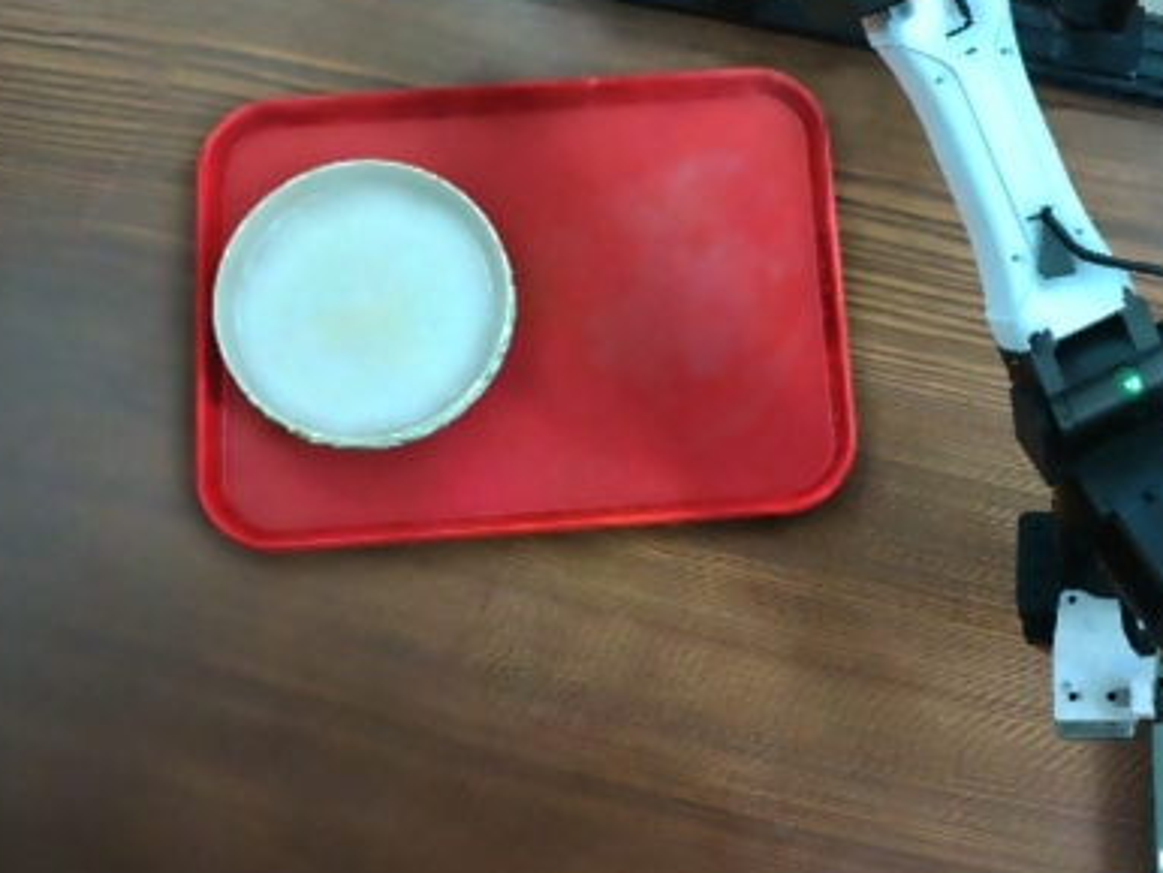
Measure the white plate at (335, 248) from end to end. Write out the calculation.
Physical size ≈ 18.5 cm
Endpoints: (229, 368), (496, 234)
Size in the image = √((496 - 229)² + (368 - 234)²) = 299 px
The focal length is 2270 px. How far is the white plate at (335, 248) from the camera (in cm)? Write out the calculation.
Distance = focal length × physical size / size in the image = 2270 × 18.5 / 299 = 140.5 cm
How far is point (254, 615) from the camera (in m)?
1.39
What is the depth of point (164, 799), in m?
1.35
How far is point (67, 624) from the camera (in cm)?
138.4
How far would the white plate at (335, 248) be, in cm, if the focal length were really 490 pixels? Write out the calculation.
Distance = focal length × physical size / size in the image = 490 × 18.5 / 299 = 30.3 cm
